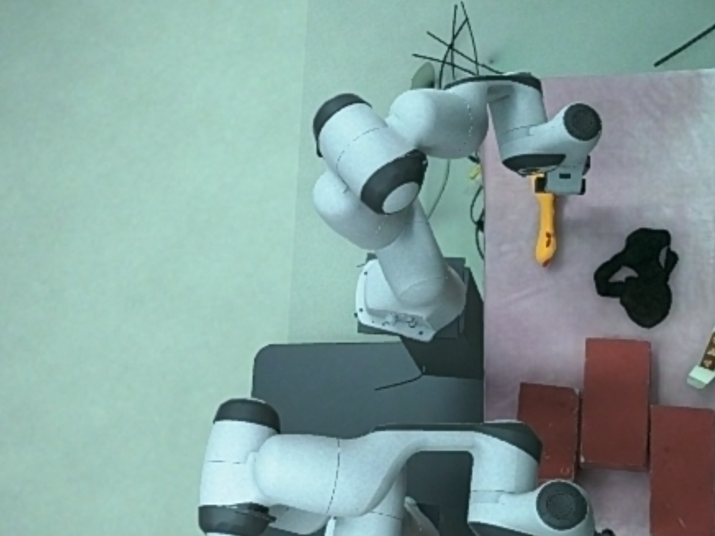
Which is closest to the camera between pixel (558, 535) and the red brick at pixel (689, 451)? -> pixel (558, 535)
how far away is the black cloth at pixel (635, 297) from the camera in this shot -> 8.7 feet
Tell me the distance between the camera and pixel (617, 363). -> 8.4 feet
